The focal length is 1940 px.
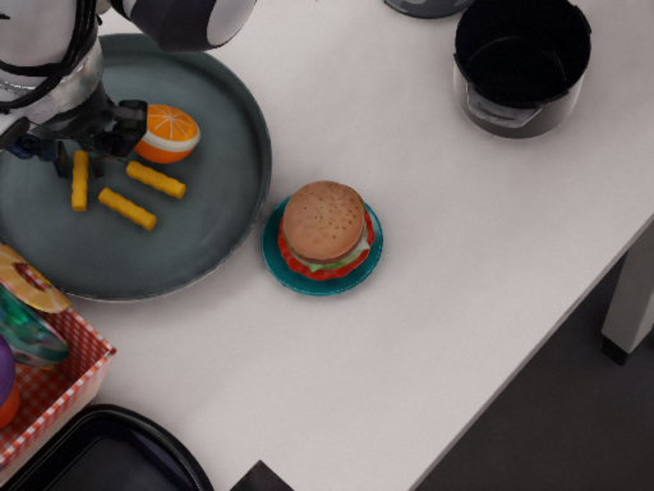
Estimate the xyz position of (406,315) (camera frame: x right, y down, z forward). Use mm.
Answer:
(66, 58, 1606)

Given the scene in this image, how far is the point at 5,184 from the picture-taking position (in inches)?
64.83

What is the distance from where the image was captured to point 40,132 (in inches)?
59.33

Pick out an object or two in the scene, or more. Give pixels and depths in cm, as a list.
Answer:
- toy burger tomato (326, 272): 159.9 cm
- toy hamburger (332, 209): 156.8 cm
- yellow toy fry (128, 207): 162.5 cm
- black pot (507, 73): 169.1 cm

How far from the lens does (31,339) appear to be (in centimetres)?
151.4

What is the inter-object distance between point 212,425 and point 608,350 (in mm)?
891

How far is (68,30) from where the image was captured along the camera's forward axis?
137.6 centimetres

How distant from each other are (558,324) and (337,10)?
1.135 feet

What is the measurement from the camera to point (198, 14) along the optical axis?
135.4 centimetres

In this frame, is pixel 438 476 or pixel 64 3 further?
pixel 438 476

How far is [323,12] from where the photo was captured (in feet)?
5.644

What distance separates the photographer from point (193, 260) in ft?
5.309

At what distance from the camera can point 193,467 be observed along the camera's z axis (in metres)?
1.521

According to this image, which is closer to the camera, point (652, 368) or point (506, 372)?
point (506, 372)

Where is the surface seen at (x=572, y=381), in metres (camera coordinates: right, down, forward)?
(0.303, 0.168, 2.384)

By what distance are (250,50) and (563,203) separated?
30.7 cm

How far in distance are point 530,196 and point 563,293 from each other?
92 millimetres

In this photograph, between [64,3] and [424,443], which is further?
[424,443]
